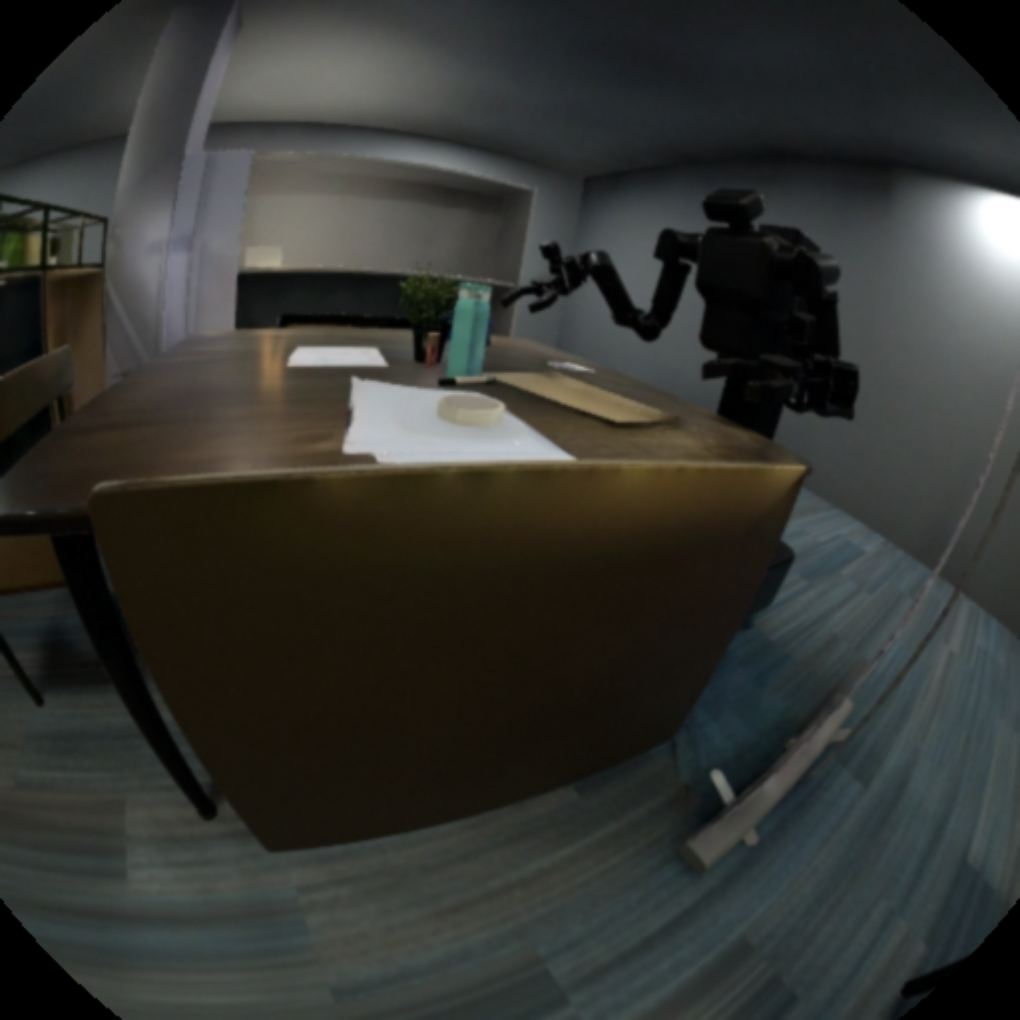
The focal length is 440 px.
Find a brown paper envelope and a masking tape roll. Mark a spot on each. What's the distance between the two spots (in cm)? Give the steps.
Brown paper envelope: at (590, 395), depth ~ 91.1 cm
Masking tape roll: at (491, 415), depth ~ 57.7 cm
Difference in the image plane ~ 23.0 cm
Depth difference = 91.1 - 57.7 = 33.4 cm
Straight-line distance = sqrt(difference in the image plane**2 + depth difference**2) = sqrt(23.0**2 + 33.4**2) = 40.6 cm
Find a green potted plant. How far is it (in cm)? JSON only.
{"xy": [421, 333], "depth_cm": 94.6}
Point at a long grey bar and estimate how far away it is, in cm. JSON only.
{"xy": [702, 847], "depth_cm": 66.4}
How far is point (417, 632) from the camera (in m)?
0.463
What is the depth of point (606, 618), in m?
0.592
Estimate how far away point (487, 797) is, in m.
0.736
